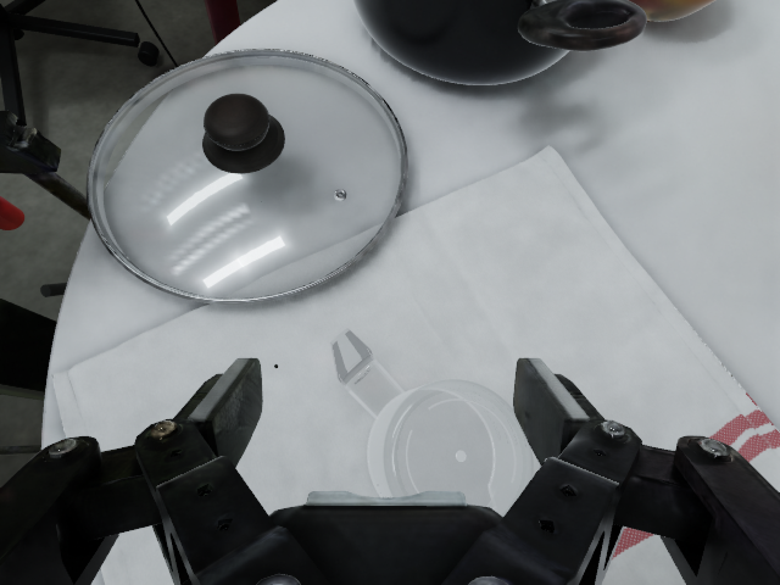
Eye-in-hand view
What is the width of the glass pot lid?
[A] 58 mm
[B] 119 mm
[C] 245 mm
[C] 245 mm
